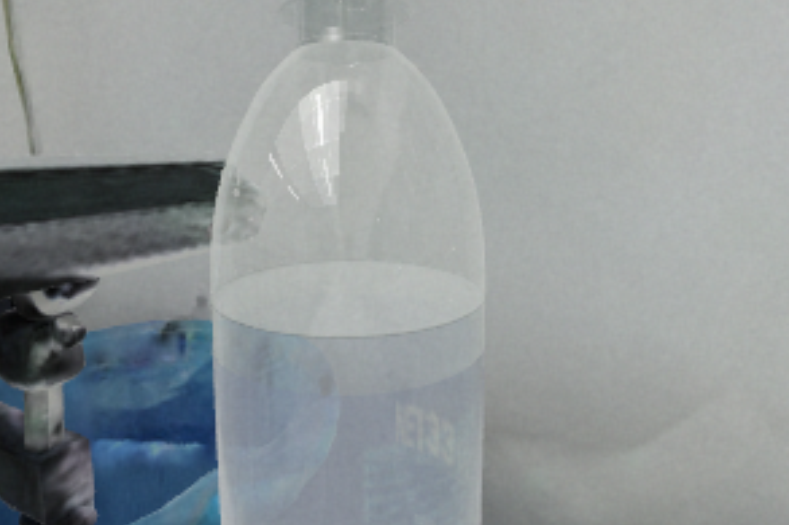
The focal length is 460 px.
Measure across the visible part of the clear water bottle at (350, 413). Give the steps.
Real size ≈ 6.2 cm
Opposite edges: (216, 413), (484, 413)
Size in pixels = 484 - 216 = 268 px
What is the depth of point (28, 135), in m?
0.867
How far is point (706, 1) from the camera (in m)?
0.412
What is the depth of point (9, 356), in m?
0.171
